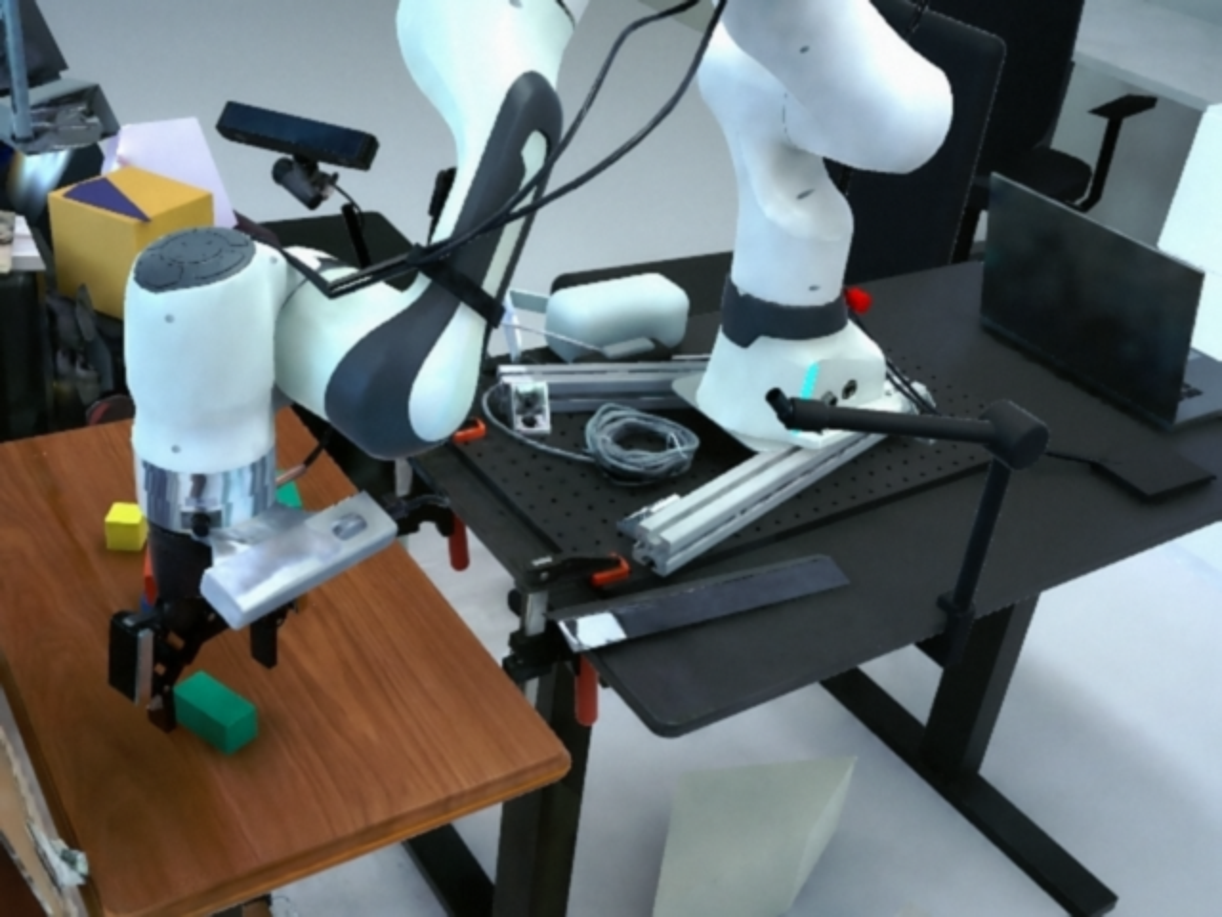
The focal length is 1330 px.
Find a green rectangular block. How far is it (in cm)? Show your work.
Location: (210, 717)
Opposite edges: (200, 735), (230, 689)
Size in pixels = √((230 - 200)² + (735 - 689)²) = 55 px
Physical size ≈ 3.8 cm
Depth = focal length · physical size / size in pixels = 1330 · 3.8 / 55 = 91.9 cm
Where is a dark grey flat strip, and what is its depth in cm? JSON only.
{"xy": [652, 606], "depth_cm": 116.1}
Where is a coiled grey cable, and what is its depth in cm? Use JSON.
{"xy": [652, 463], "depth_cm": 130.5}
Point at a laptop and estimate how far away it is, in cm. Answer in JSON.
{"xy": [1089, 321], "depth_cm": 160.3}
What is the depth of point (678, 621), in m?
1.156
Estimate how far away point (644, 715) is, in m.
1.072
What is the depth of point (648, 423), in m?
1.400
